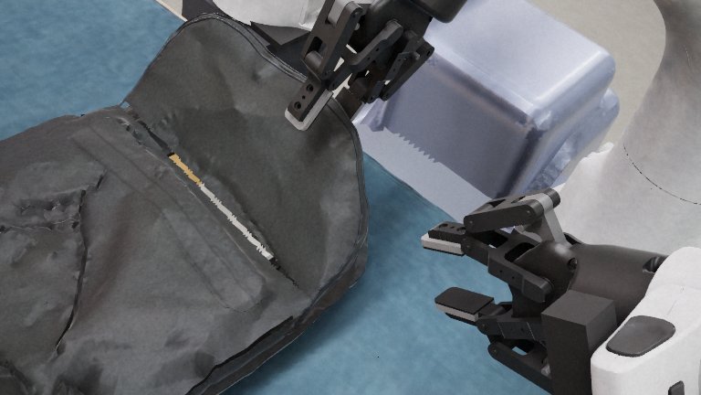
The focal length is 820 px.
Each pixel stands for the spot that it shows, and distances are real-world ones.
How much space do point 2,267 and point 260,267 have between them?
191mm

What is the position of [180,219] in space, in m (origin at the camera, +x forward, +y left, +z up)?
(0.636, 0.133, -0.017)

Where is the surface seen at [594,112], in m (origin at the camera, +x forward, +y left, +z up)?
(1.031, -0.308, 0.107)

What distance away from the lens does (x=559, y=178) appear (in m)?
1.016

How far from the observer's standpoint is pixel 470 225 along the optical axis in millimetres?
505

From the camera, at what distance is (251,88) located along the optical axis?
677mm

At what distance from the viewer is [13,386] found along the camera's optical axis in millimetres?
542

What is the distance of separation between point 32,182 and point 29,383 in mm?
177

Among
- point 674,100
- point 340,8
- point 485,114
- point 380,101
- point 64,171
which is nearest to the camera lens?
point 340,8

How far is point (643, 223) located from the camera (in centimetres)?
69.4

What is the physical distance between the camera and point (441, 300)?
0.566 meters

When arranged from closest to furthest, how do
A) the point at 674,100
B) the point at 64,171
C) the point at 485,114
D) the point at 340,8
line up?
the point at 340,8, the point at 674,100, the point at 64,171, the point at 485,114

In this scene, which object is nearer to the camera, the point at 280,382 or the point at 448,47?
the point at 280,382

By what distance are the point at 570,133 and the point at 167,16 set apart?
49.4 centimetres

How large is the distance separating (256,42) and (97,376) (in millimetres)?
303

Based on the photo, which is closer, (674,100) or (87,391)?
(87,391)

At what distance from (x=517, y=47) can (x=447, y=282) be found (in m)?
0.356

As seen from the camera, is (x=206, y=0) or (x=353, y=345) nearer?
(x=353, y=345)

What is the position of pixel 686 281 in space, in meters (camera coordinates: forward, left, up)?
(0.403, -0.166, -0.041)

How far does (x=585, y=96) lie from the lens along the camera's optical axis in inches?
37.51

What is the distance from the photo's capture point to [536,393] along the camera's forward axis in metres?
0.679

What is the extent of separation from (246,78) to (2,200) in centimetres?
21.6

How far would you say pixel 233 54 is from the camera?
2.278 ft
